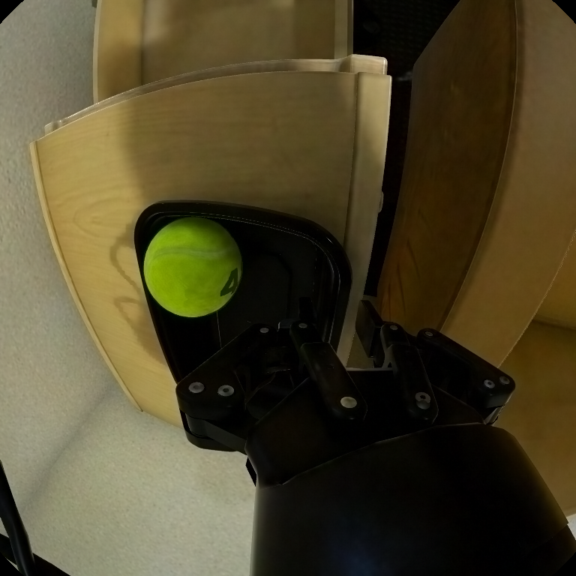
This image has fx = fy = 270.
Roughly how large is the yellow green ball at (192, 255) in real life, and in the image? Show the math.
Actual size ≈ 6.3 cm
Edges: (192, 216), (192, 318)
Size in pixels = 318 - 216 = 102 px
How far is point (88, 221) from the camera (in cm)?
22.8
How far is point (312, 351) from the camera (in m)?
0.098
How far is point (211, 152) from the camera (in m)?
0.161
